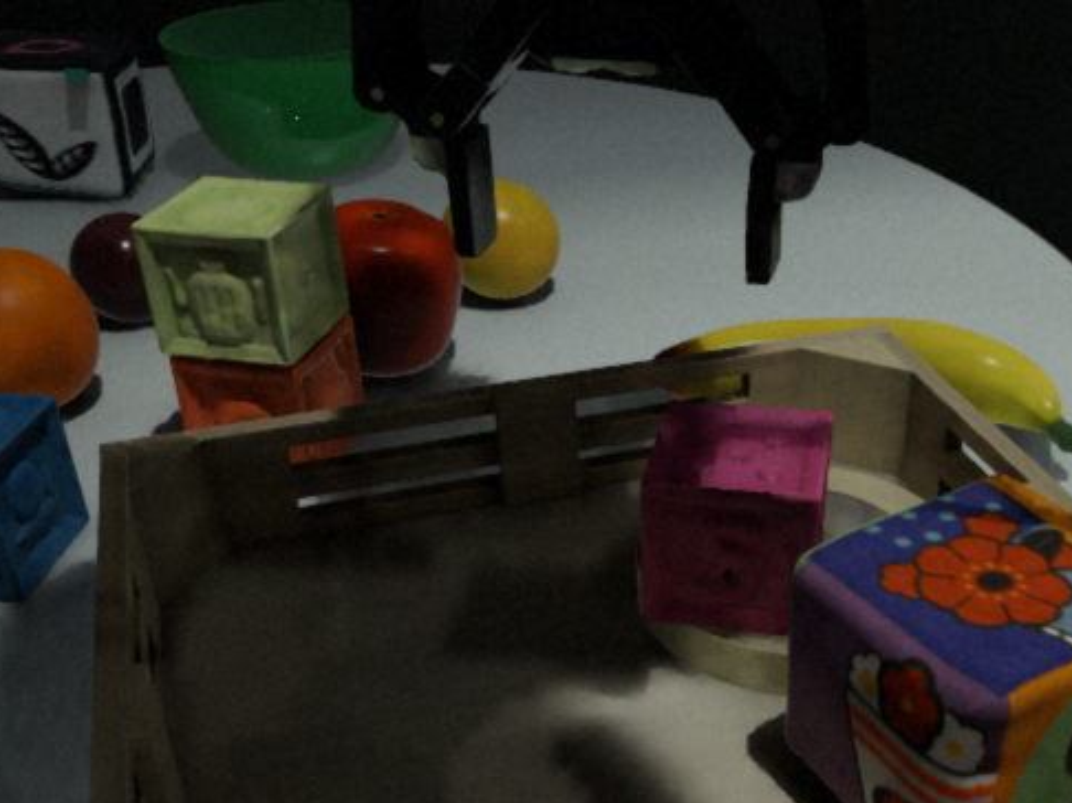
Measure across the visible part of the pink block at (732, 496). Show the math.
Physical span: about 7.2 cm
Opposite edges: (720, 628), (741, 405)
Apparent span = sqrt((741 - 720)^2 + (628 - 405)^2) = 224 px
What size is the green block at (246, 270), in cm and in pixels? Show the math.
Physical span: about 7.4 cm
Opposite edges: (145, 287), (341, 256)
Apparent span = sqrt((341 - 145)^2 + (287 - 256)^2) = 198 px
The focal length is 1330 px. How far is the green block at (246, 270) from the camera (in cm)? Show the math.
Distance from the camera = focal length * physical span / apparent span = 1330 * 7.4 / 198 = 49.7 cm
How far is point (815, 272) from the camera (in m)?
0.709
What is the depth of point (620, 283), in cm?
69.5
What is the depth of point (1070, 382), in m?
0.606
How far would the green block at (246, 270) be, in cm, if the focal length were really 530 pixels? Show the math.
Distance from the camera = focal length * physical span / apparent span = 530 * 7.4 / 198 = 19.8 cm
